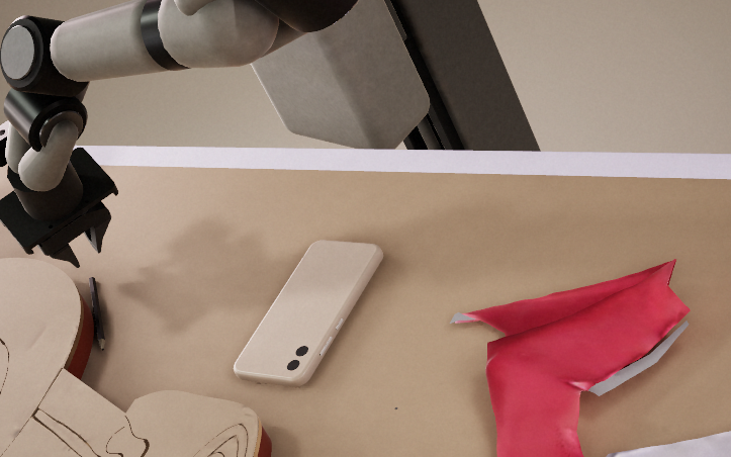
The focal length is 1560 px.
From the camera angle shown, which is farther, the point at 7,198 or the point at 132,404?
the point at 7,198

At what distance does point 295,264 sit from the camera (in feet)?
4.744

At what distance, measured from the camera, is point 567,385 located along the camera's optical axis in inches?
45.73

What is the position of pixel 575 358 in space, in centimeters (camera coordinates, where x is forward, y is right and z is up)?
(118.3, 16.0, -9.9)

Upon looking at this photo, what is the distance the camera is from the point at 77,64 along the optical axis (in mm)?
1268

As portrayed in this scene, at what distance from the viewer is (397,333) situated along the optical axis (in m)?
1.323

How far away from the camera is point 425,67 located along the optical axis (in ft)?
5.592

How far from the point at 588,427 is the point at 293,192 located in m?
0.473

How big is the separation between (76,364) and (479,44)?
600 mm

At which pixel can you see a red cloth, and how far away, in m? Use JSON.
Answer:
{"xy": [568, 327], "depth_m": 1.210}

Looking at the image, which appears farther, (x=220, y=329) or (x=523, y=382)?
(x=220, y=329)

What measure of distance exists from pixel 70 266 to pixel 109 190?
0.610ft

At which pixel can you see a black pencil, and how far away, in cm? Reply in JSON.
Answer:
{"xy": [100, 333], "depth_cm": 147.5}

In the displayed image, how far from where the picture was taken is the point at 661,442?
1128mm

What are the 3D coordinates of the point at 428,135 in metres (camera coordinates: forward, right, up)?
(1.786, 0.072, 0.106)

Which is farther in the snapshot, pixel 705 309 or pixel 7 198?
pixel 7 198

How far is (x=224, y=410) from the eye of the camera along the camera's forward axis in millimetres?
1293

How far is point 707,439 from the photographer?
110.2 centimetres

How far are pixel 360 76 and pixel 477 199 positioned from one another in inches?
9.25

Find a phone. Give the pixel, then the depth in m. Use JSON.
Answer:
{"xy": [277, 337], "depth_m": 1.363}
